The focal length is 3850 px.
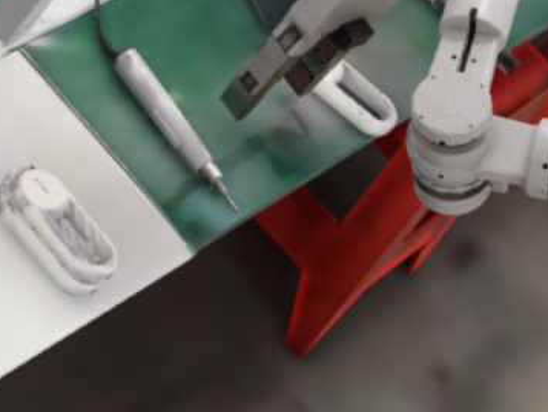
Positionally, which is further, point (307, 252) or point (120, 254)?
point (307, 252)

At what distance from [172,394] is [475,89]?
1439mm

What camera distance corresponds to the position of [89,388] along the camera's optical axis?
5.307 metres

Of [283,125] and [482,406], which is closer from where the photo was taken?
[283,125]

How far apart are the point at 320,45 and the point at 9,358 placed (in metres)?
0.600

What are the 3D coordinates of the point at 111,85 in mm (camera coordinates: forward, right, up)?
(4515, -191, 141)

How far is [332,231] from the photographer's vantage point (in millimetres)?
5492

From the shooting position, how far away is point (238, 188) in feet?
14.864

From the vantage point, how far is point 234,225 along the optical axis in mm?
4502

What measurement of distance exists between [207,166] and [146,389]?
93.8cm

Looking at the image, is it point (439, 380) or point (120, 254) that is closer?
point (120, 254)

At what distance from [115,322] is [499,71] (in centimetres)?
65.3

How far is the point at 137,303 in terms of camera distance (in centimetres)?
546.6

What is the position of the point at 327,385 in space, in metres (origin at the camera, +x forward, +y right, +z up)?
(5.586, 0.078, -0.260)

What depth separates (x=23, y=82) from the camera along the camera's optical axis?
4.415 metres

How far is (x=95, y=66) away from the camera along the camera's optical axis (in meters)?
4.520

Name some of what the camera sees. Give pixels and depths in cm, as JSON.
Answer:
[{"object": "electric screwdriver", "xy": [134, 69], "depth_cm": 450.8}]

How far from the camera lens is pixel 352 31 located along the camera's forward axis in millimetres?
4375
